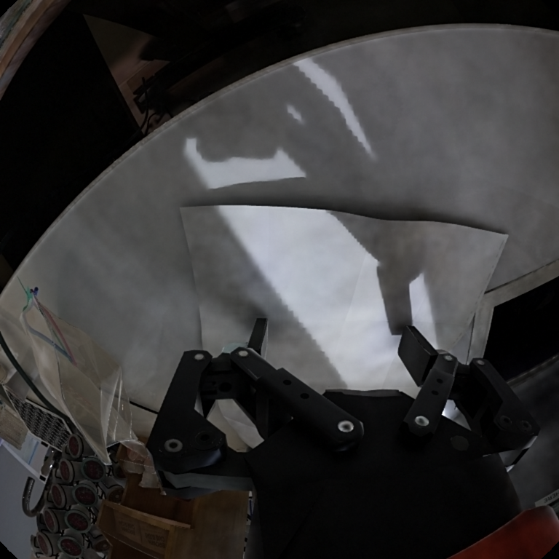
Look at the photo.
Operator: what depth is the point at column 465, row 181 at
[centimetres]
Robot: 9.8 cm.
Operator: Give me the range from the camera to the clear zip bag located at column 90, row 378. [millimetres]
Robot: 132 mm.
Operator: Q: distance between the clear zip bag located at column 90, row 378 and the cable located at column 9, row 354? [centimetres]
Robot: 24.1 cm.
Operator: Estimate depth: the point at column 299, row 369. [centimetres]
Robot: 18.0 cm.
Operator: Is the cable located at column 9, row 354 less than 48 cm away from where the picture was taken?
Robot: Yes.
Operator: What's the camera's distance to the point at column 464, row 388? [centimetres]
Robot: 10.2 cm.
